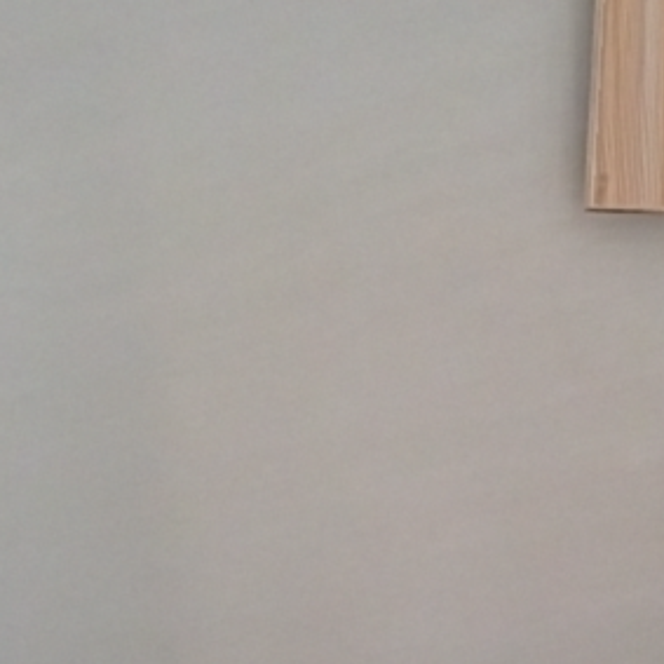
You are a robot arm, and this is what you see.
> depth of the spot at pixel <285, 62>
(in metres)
Looks like 0.243 m.
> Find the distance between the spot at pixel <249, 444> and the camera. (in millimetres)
Maybe 243 mm.
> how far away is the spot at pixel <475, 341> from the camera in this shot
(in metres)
Depth: 0.242 m.
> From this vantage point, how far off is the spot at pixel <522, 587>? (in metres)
Looks like 0.243 m.
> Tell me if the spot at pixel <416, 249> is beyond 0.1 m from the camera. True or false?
true
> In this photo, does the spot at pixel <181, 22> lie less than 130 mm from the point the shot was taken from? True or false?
false
